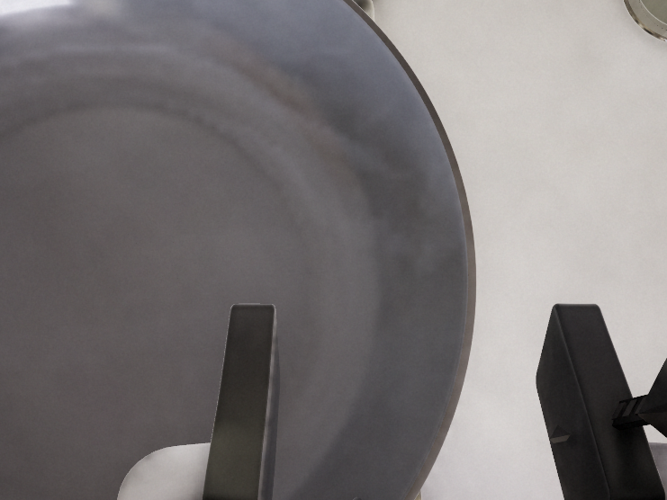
The depth of the surface at <603, 40> exceeds that of the surface at <30, 487> by 8.0cm.
In this image, the depth of the surface at <229, 281> is roughly 24.8cm.
Out of the surface at <313, 341> and the surface at <165, 470>, the one further from the camera is the surface at <313, 341>.
